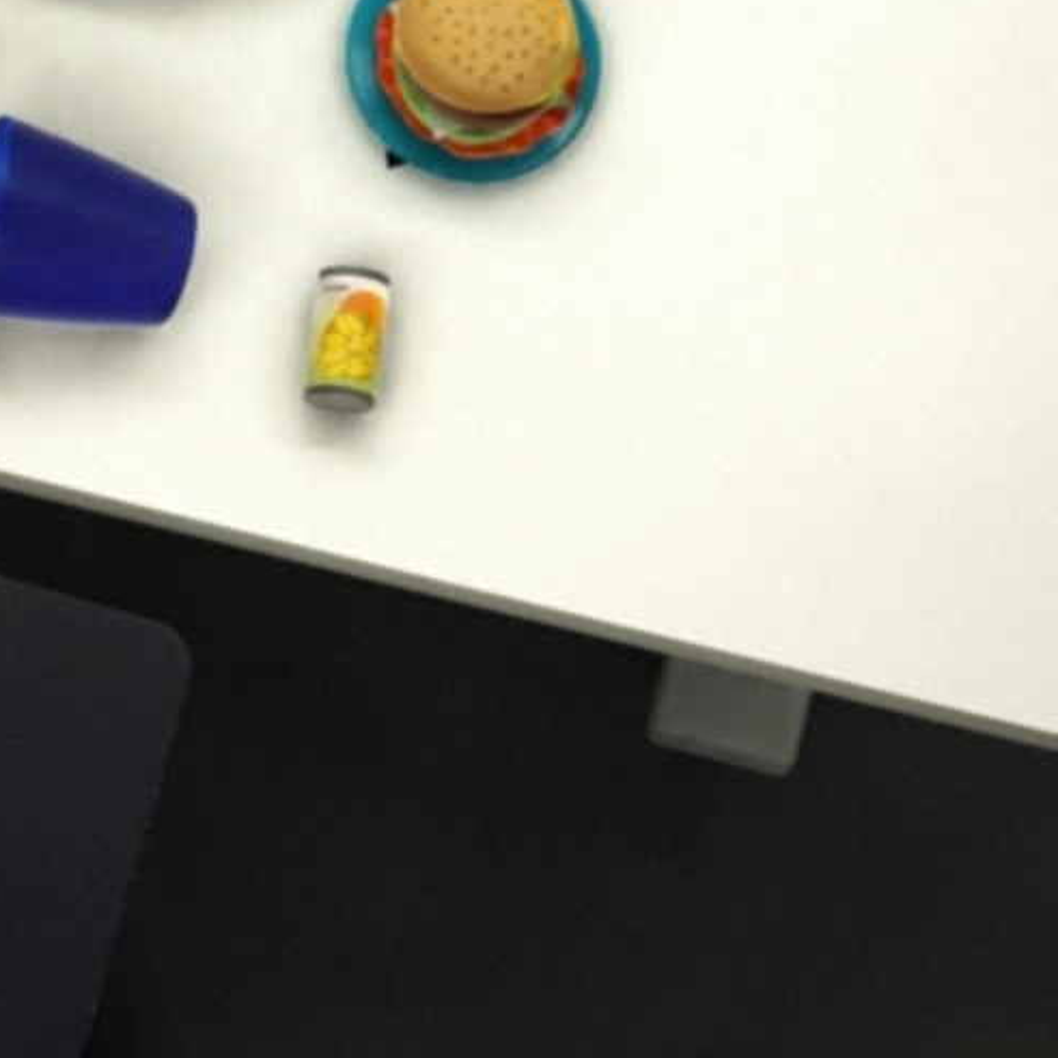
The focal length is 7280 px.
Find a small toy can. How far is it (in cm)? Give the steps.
Pixel: (352, 382)
Opposite edges: (337, 411), (357, 267)
Apparent span = √((357 - 337)² + (411 - 267)²) = 145 px
Actual span ≈ 5.5 cm
Distance = focal length × actual span / apparent span = 7280 × 5.5 / 145 = 276.1 cm
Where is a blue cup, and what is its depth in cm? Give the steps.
Pixel: (57, 248)
Opposite edges: (54, 322), (97, 153)
Apparent span = √((97 - 54)² + (322 - 153)²) = 174 px
Actual span ≈ 6.6 cm
Distance = focal length × actual span / apparent span = 7280 × 6.6 / 174 = 276.1 cm
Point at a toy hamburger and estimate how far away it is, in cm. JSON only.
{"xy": [485, 44], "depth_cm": 275.0}
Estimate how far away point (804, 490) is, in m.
2.779
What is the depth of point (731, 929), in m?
3.482
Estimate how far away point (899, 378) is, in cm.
279.2
